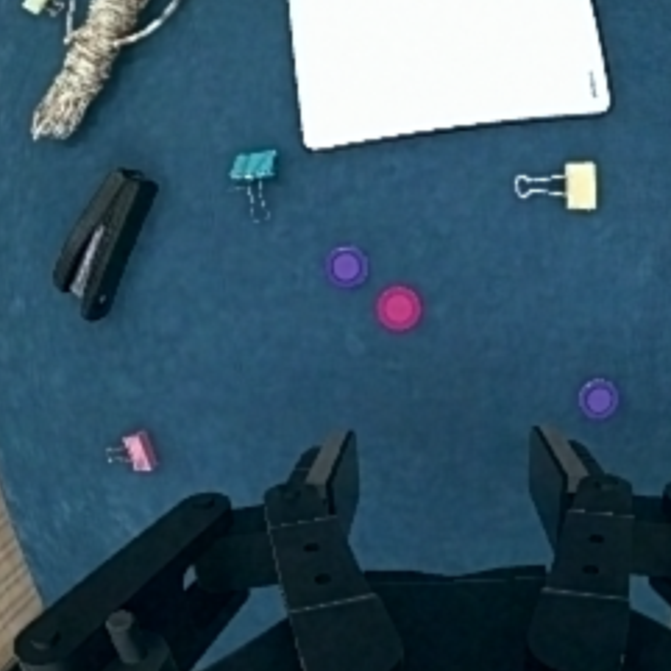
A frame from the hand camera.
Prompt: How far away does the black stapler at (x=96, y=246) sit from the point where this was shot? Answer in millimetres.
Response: approx. 408 millimetres

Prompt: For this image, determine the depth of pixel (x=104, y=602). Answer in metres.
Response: approx. 0.075 metres

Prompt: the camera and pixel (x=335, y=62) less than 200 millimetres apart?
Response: no

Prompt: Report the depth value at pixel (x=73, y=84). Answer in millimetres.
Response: approx. 375 millimetres

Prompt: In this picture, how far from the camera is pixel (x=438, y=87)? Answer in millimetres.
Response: approx. 348 millimetres

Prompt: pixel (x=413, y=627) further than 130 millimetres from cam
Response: no

